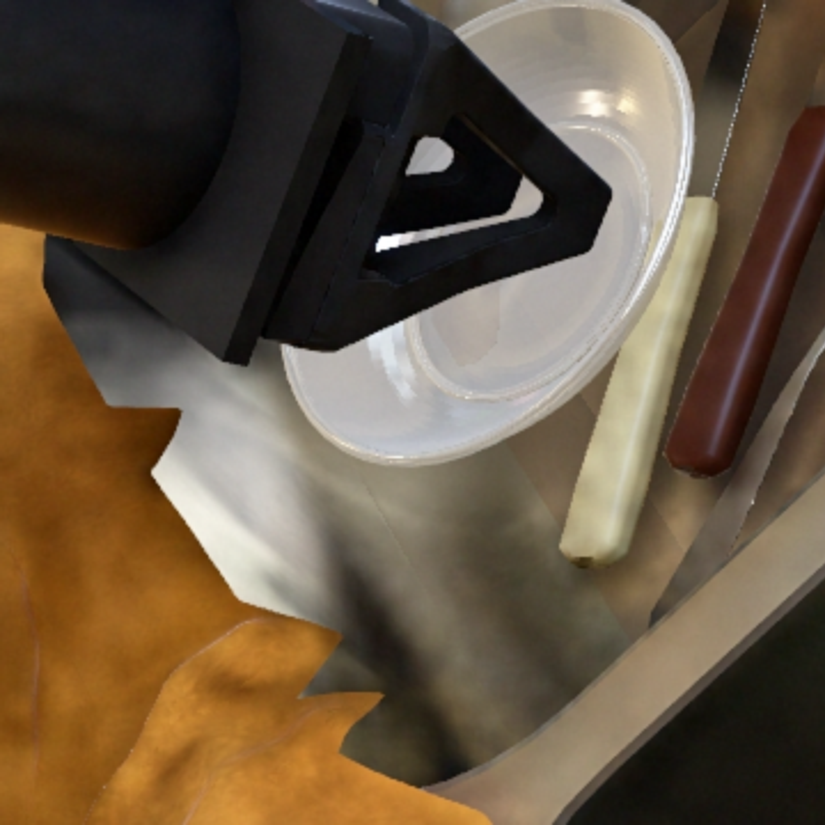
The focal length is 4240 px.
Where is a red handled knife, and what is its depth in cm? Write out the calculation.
Position in the image: (732, 372)
Endpoints: (754, 225), (810, 247)
Apparent size = sqrt((810 - 754)^2 + (247 - 225)^2) = 60 px
Real size ≈ 1.4 cm
Distance = focal length * real size / apparent size = 4240 * 1.4 / 60 = 98.9 cm
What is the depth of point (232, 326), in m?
0.773
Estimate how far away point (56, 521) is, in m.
0.845
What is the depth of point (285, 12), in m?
0.776
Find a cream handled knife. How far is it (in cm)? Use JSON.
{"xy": [629, 388], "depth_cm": 97.6}
